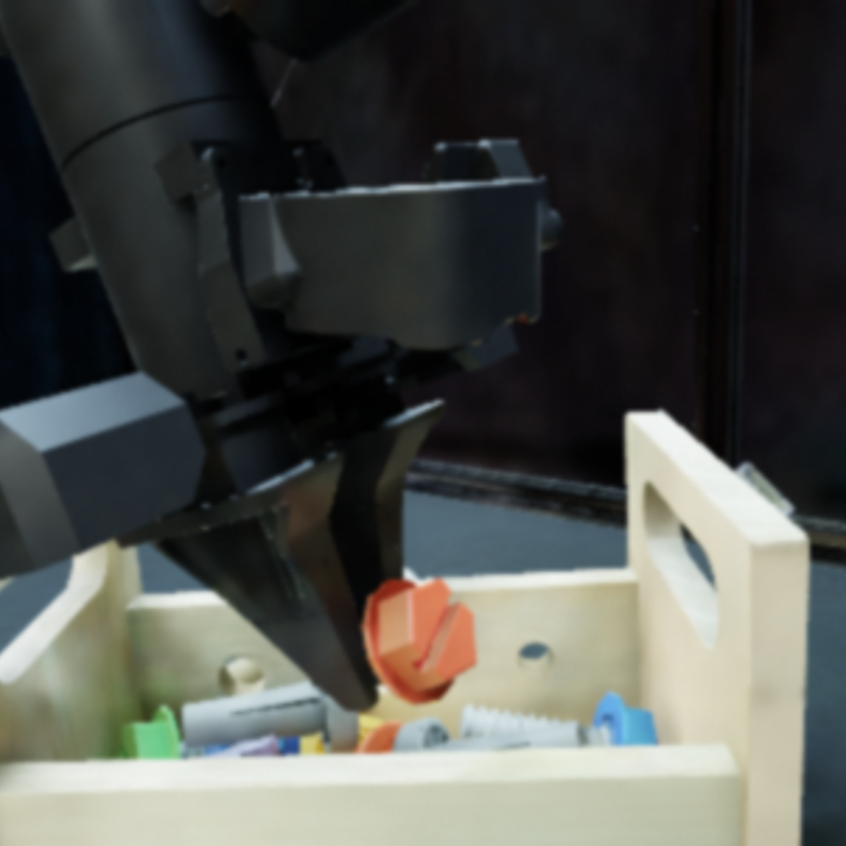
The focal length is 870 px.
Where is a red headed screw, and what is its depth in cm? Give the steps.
Pixel: (430, 654)
Edges: (412, 579), (426, 702)
Apparent size = √((426 − 412)² + (702 − 579)²) = 124 px
Actual size ≈ 3.3 cm
Depth = focal length × actual size ÷ apparent size = 870 × 3.3 ÷ 124 = 23.2 cm
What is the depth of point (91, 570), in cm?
29.2
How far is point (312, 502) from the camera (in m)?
0.203
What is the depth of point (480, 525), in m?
0.573
